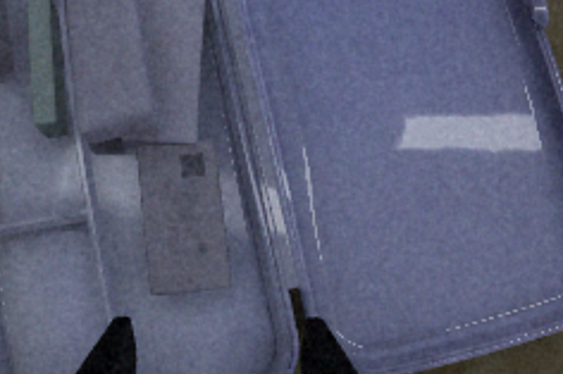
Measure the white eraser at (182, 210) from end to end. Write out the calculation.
Real span ~ 4.3 cm
Edge pixels: (176, 145), (191, 292)
Apparent span = sqrt((191 - 176)**2 + (292 - 145)**2) = 148 px
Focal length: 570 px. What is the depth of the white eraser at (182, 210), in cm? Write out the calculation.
Distance = focal length * real span / apparent span = 570 * 4.3 / 148 = 16.6 cm
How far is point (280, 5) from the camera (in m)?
0.186
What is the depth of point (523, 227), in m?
0.153
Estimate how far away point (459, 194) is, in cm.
16.0
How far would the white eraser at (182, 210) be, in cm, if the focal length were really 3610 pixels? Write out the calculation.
Distance = focal length * real span / apparent span = 3610 * 4.3 / 148 = 104.9 cm
